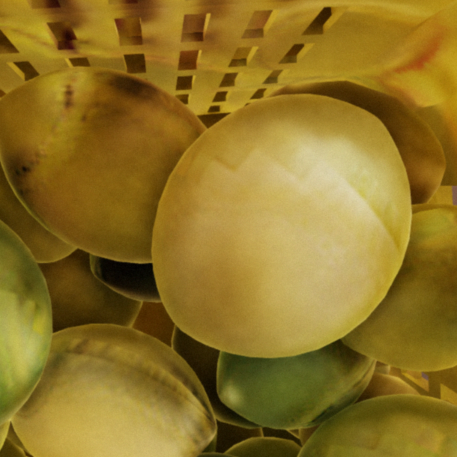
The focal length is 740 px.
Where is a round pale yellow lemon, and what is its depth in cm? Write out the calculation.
Location: (315, 231)
Edges: (245, 355), (320, 95)
Size in pixels = √((320 − 245)² + (355 − 95)²) = 271 px
Real size ≈ 5.6 cm
Distance = focal length × real size ÷ size in pixels = 740 × 5.6 ÷ 271 = 15.3 cm
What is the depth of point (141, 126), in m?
0.18
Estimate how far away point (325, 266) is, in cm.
14.3
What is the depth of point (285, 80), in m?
0.27
